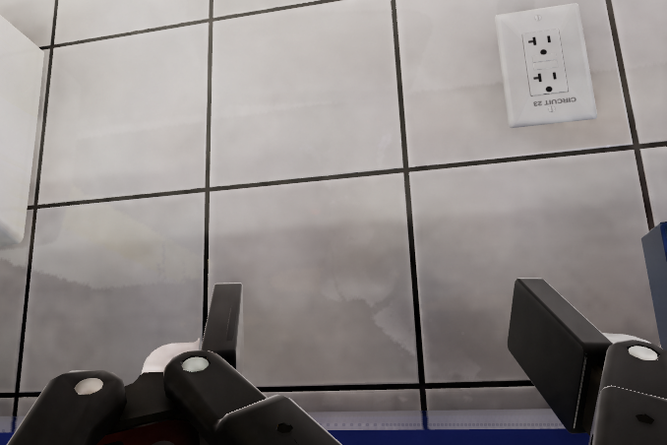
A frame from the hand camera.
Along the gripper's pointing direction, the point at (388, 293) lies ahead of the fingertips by thirty-five centimetres.
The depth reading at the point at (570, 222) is fifty-four centimetres.
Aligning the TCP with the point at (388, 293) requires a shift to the right.
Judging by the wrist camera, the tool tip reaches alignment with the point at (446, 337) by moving down.
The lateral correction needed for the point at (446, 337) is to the right.
